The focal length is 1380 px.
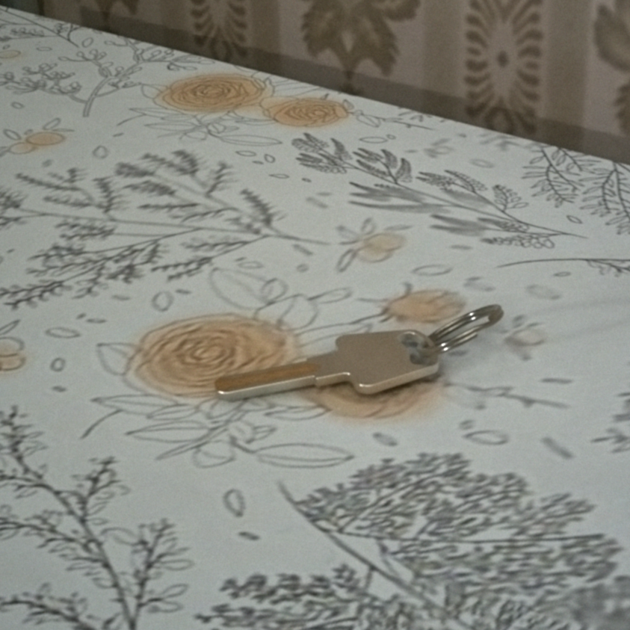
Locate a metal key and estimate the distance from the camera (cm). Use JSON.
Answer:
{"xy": [374, 365], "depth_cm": 32.1}

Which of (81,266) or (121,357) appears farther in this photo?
(81,266)

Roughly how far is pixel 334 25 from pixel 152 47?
7.2cm

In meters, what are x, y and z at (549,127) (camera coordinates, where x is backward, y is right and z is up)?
(-0.489, 0.083, 0.066)

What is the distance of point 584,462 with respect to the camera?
11.41 inches

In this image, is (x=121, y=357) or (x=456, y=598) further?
(x=121, y=357)

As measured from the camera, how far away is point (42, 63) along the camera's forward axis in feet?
1.749

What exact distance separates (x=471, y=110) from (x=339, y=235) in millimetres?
139

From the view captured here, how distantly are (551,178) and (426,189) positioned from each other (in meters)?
0.038

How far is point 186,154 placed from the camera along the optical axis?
44.7 cm

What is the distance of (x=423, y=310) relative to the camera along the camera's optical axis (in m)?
0.350

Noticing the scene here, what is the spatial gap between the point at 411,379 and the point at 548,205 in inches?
4.17

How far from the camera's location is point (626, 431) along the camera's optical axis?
0.981ft

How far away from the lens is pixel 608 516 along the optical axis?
273mm

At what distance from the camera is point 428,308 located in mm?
351

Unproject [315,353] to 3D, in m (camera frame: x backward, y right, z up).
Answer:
(-0.334, 0.000, -0.009)

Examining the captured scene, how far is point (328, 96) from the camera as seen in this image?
488 millimetres
